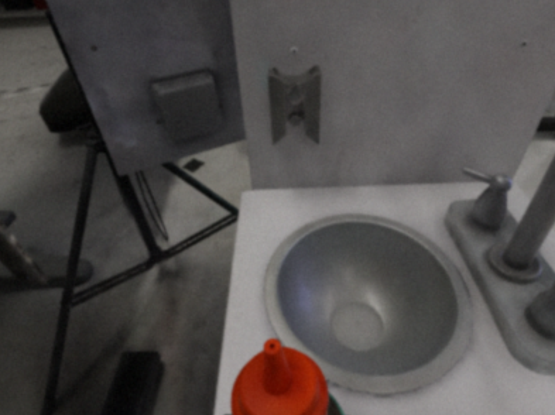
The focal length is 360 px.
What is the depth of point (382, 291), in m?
0.352
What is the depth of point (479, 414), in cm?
22.3
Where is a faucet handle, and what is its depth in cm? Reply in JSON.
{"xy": [499, 184], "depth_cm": 29.7}
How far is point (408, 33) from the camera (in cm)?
29.5
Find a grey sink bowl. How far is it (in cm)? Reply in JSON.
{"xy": [332, 301], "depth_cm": 35.1}
